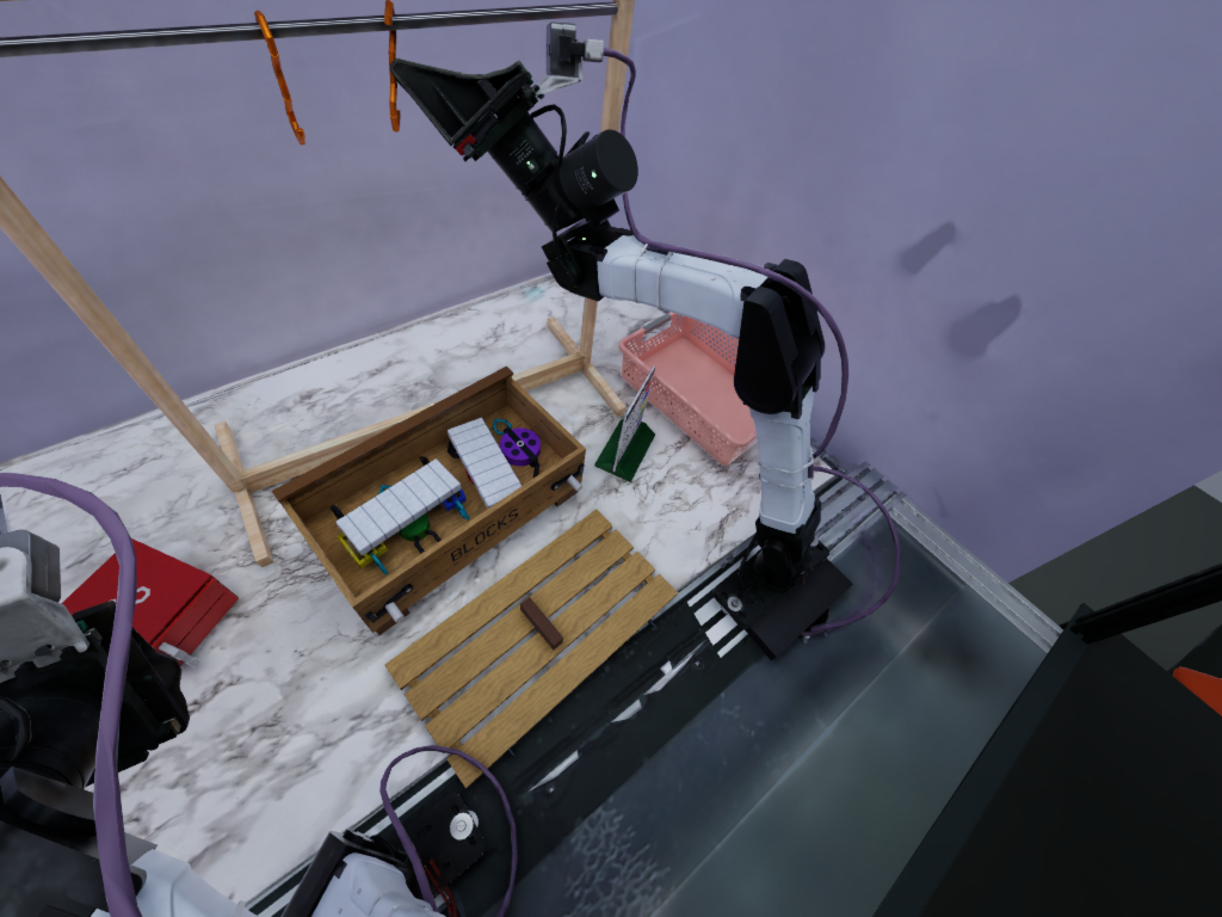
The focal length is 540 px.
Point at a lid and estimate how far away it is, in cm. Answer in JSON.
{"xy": [426, 703], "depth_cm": 65.5}
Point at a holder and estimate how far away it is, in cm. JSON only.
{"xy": [629, 466], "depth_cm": 89.1}
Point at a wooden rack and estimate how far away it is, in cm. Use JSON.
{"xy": [68, 285], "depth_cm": 48.8}
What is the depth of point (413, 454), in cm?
80.2
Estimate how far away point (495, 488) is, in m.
0.76
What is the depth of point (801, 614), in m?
0.78
